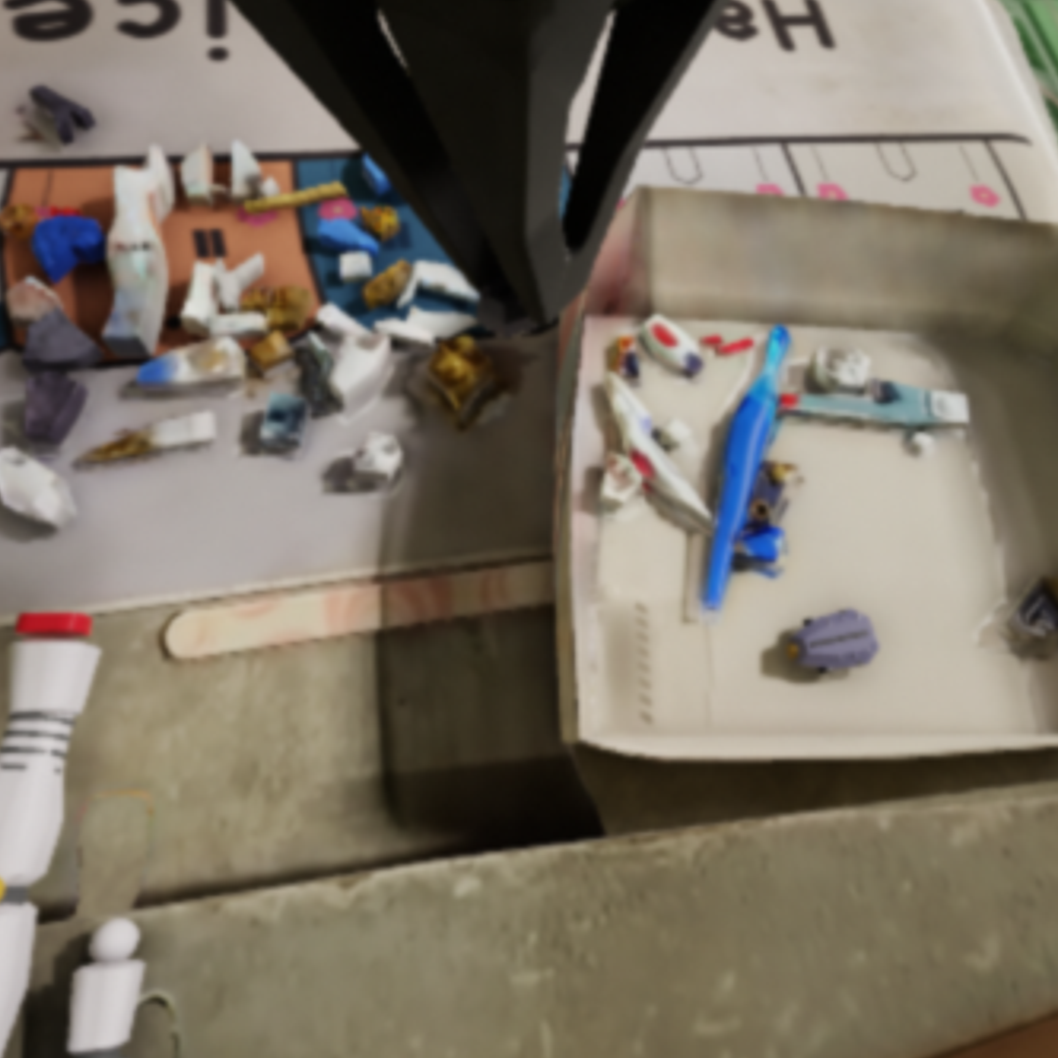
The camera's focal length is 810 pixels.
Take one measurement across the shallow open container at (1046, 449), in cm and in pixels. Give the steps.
Real size ≈ 18.0 cm
Opposite edges: (926, 209), (926, 755)
Size in the image = 755 - 209 = 546 px
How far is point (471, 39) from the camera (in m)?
0.083
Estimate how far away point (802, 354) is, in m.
0.299
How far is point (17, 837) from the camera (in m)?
0.170
